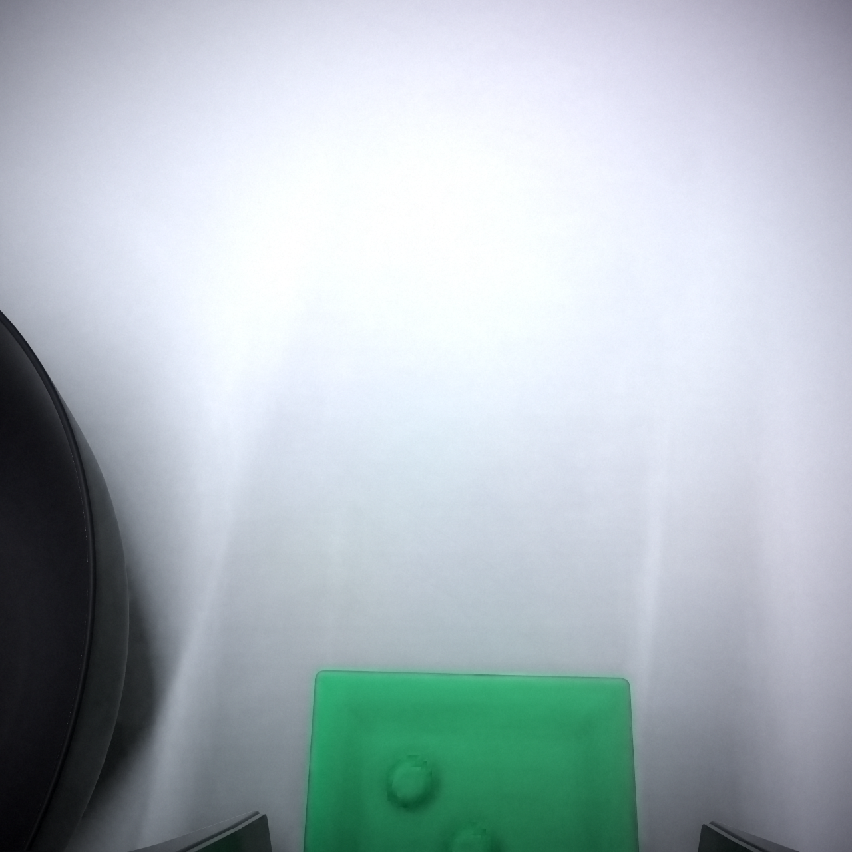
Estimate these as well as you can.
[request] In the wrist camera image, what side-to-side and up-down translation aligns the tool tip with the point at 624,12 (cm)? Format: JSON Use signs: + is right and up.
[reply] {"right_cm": 4.1, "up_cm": 12.8}
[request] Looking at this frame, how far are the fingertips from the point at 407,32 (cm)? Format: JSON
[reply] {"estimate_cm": 22.4}
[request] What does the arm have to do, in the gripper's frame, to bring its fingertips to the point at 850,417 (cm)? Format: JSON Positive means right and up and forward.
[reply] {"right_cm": 9.1, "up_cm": 3.8, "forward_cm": 9.5}
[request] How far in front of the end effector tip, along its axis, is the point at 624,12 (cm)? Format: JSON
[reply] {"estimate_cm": 18.8}
